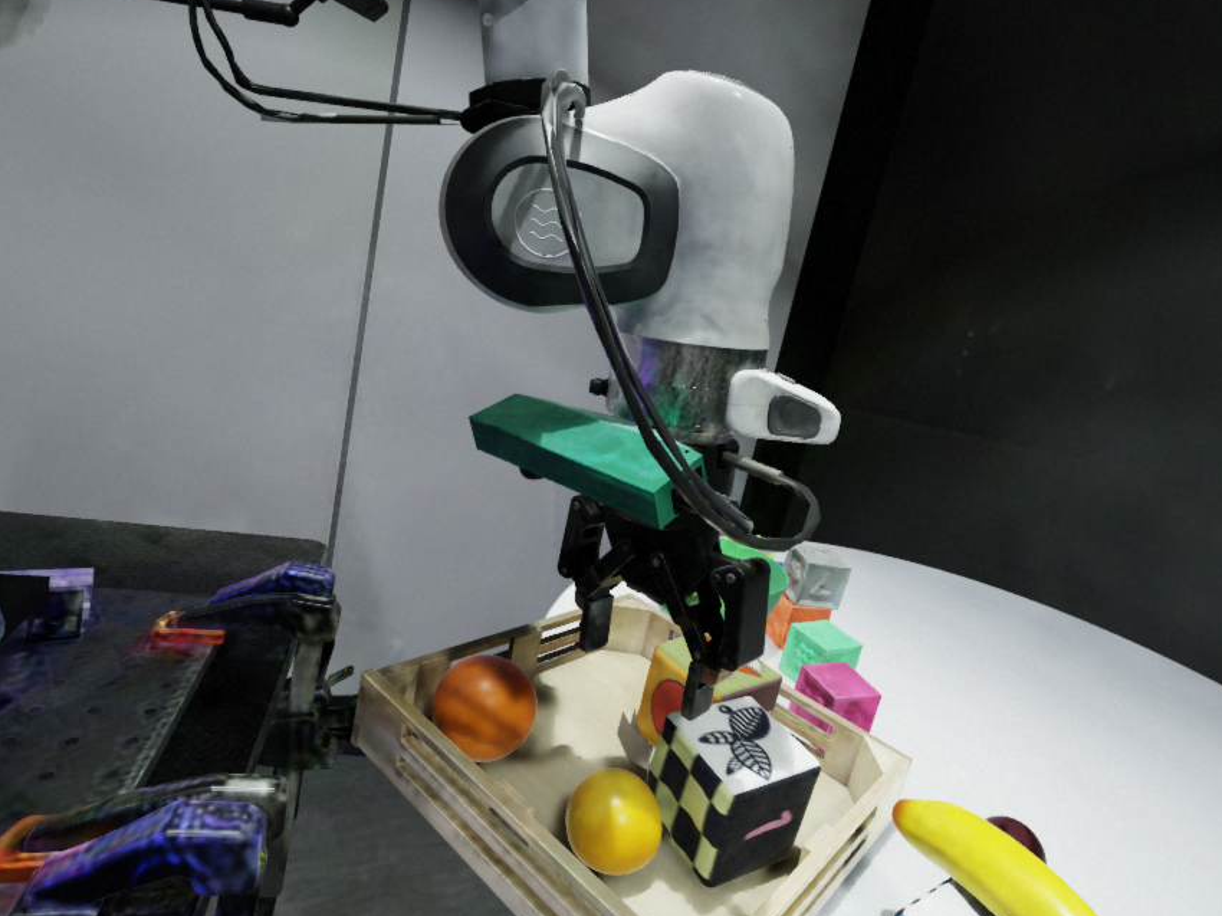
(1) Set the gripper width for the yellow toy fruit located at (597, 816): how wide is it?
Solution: 0.057 m.
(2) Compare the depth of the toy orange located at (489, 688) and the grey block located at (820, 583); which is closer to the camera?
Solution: The toy orange.
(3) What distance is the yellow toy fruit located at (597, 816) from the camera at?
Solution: 0.418 m.
